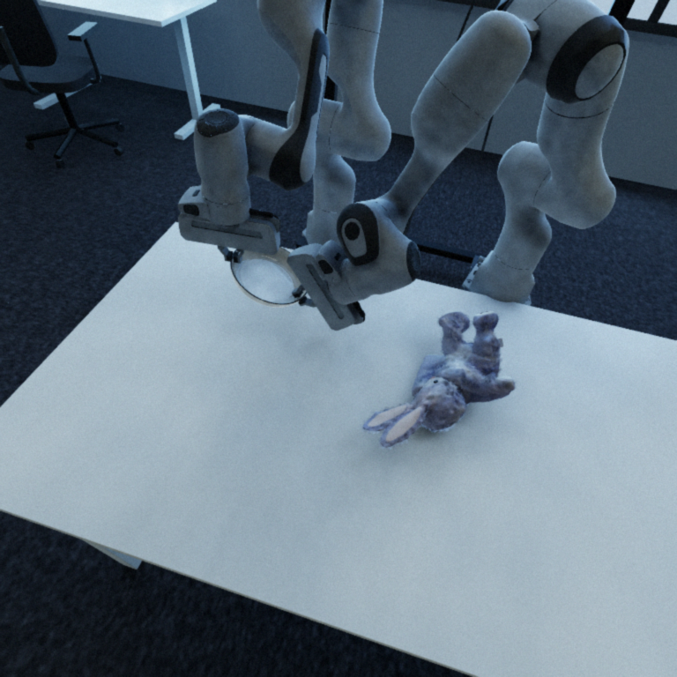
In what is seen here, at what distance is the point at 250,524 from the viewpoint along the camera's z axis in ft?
2.220

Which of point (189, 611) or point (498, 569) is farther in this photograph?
point (189, 611)

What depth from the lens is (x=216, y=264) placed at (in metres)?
1.080

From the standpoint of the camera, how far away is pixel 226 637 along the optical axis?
1178 millimetres

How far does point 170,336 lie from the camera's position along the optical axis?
916 millimetres

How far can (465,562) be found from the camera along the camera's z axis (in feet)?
2.175

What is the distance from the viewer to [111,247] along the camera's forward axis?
2.217m

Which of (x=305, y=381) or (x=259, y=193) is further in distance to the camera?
(x=259, y=193)

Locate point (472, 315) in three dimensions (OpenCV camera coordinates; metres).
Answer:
(0.337, -0.059, 1.025)

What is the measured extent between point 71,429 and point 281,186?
1.965 feet

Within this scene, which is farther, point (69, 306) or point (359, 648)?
point (69, 306)

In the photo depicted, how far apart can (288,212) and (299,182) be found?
1.875m

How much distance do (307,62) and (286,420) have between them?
637mm

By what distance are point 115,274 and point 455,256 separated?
1781 millimetres

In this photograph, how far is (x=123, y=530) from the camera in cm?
65.8

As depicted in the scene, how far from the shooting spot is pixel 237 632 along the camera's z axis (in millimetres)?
1187

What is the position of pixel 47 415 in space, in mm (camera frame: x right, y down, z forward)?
(-555, 147, 775)
